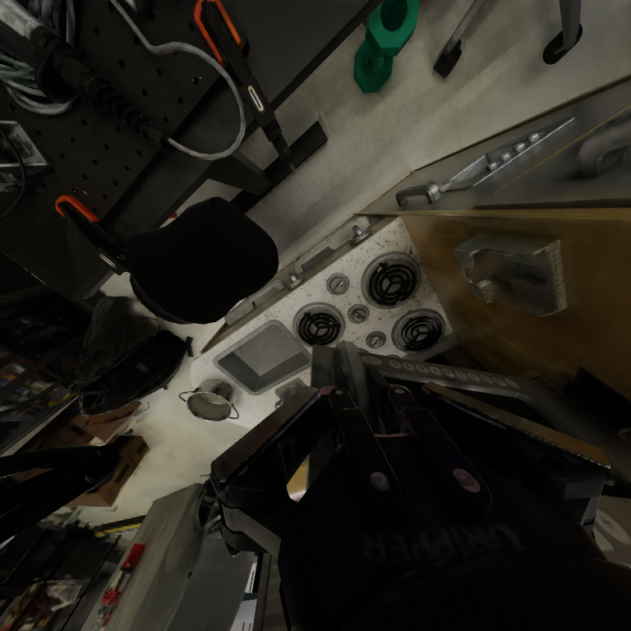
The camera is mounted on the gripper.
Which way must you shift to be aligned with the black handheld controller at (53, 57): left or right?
Left

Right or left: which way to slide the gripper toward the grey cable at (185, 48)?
Left

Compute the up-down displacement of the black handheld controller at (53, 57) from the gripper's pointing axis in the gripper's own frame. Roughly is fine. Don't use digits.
Twenty-six centimetres up

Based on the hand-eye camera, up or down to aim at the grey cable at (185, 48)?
Up

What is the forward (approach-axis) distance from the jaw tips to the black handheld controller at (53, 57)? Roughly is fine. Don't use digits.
Five centimetres

